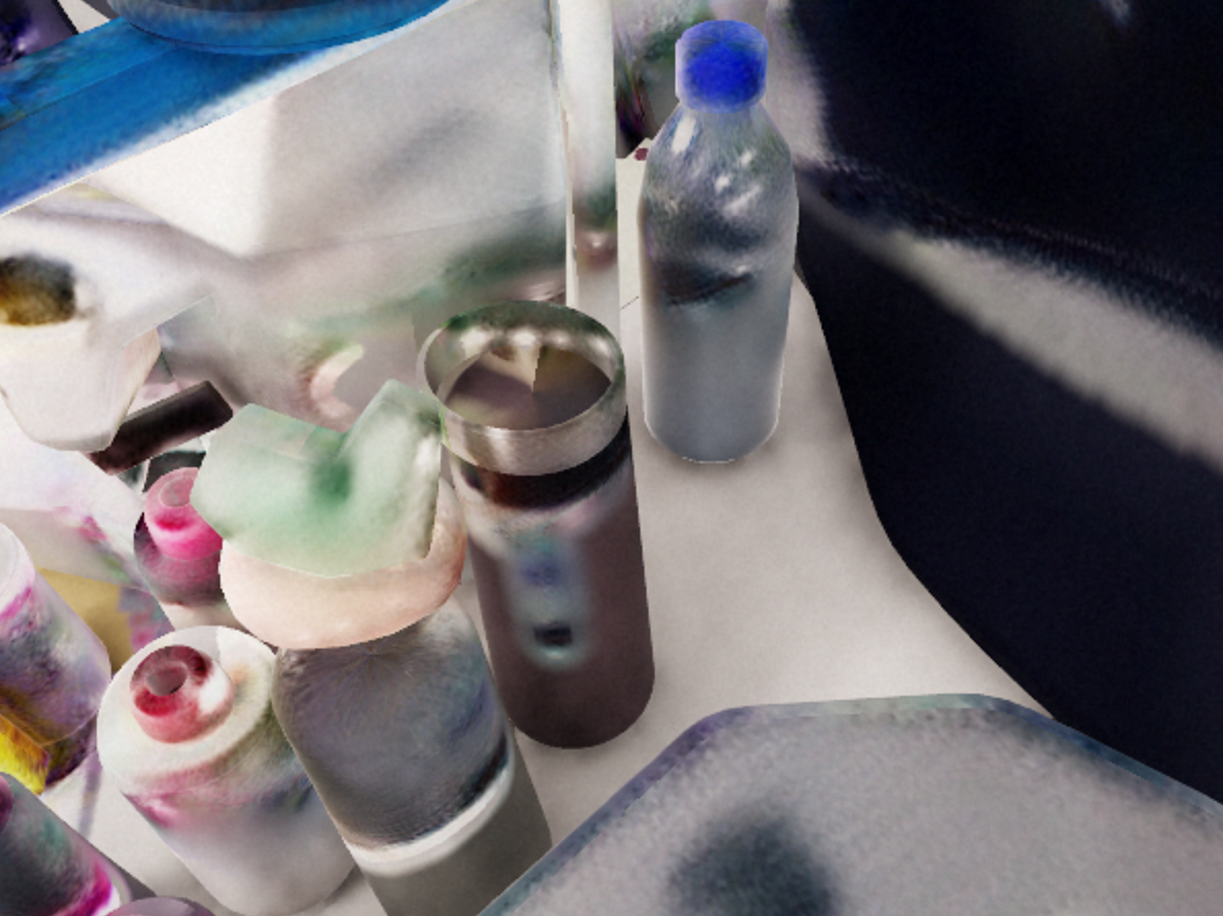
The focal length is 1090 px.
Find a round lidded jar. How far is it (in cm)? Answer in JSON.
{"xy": [29, 676], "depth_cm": 40.3}
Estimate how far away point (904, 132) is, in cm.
47.4
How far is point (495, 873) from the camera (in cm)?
33.5
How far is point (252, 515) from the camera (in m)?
0.249
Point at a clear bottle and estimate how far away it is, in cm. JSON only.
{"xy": [715, 258], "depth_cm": 41.0}
